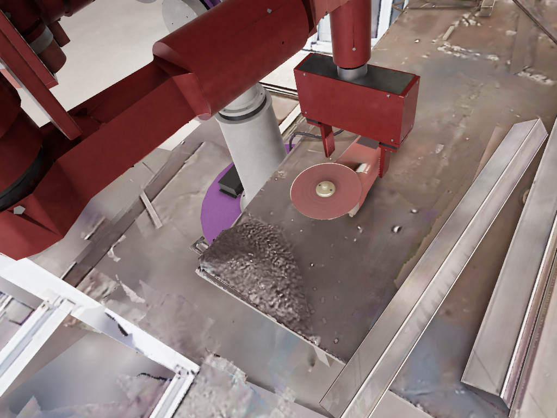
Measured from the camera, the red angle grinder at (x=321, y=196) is 51.9 cm away.
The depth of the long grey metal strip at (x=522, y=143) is 56.5 cm.
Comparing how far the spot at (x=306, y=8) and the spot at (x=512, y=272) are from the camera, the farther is the spot at (x=512, y=272).
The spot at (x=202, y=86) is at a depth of 22.7 cm.
